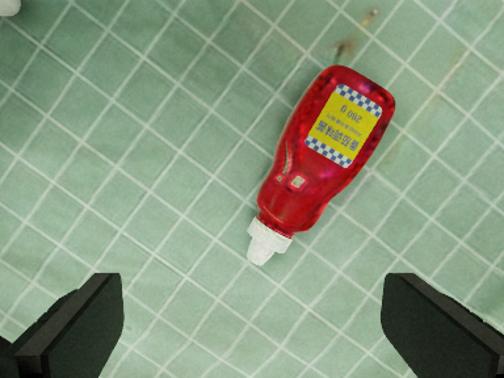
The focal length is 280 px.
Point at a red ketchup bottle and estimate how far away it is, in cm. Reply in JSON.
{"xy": [293, 190], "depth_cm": 23.0}
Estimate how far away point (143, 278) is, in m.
0.283
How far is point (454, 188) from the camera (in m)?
0.278
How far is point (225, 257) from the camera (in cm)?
28.3
